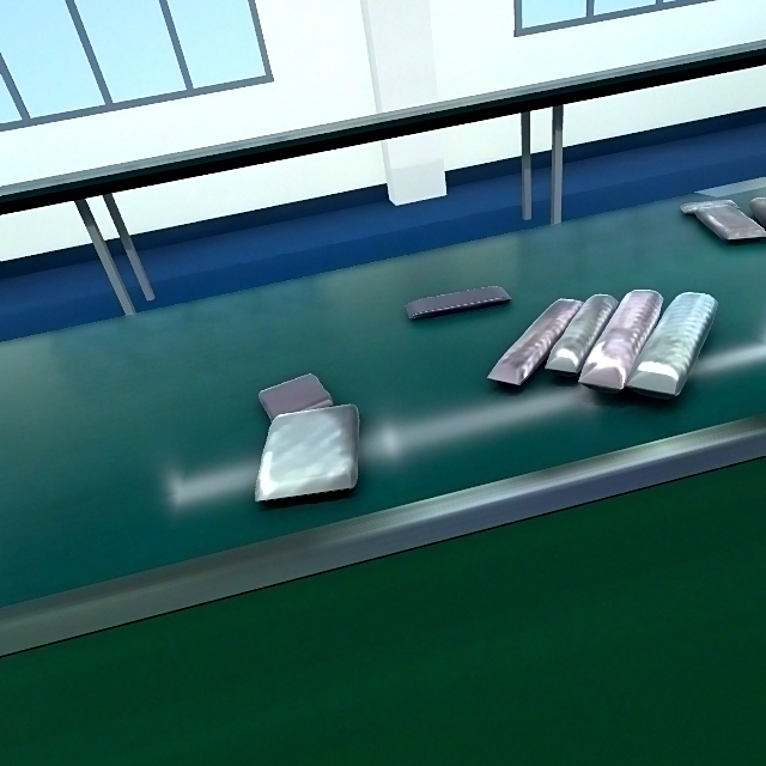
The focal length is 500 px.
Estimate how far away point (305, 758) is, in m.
0.13
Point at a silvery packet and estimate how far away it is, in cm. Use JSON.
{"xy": [293, 455], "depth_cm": 22.1}
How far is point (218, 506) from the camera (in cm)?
21.5
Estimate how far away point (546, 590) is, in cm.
16.1
